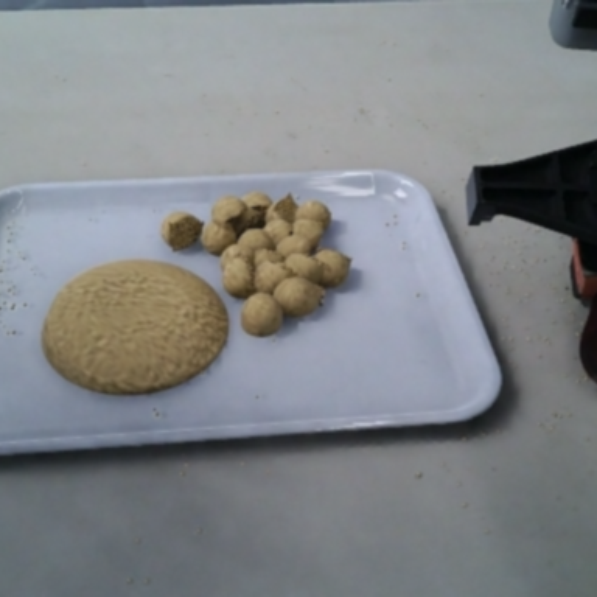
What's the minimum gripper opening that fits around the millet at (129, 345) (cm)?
9.0 cm
